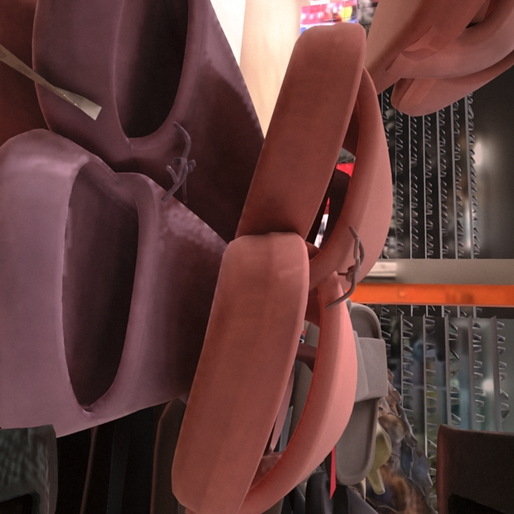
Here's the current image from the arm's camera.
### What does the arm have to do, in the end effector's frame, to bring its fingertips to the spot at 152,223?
In gripper coordinates, the offset from the fingertips to the spot at 152,223 is 3.4cm left, 4.0cm up and 9.4cm forward.

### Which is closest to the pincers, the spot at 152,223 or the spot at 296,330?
From the fingertips, the nearer of the spot at 152,223 and the spot at 296,330 is the spot at 296,330.

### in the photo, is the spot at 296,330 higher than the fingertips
Yes.

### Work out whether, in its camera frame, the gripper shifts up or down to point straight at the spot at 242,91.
In the gripper's camera frame, the direction toward the spot at 242,91 is up.

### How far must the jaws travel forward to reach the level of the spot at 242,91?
Moving straight along its axis, the tool tip reaches the level of the spot at 242,91 after 17.4cm.

